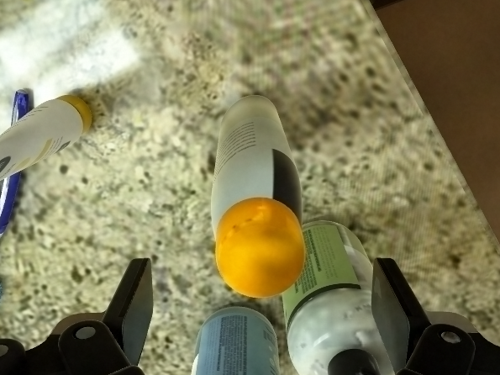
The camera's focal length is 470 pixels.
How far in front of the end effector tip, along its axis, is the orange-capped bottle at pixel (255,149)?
60 mm
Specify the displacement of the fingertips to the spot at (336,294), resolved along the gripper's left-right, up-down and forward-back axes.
45 mm right, 65 mm down, 84 mm forward
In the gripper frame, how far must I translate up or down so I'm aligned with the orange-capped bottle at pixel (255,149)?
28 mm up
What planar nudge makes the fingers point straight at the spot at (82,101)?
124 mm left, 27 mm up
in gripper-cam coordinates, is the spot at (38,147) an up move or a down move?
up
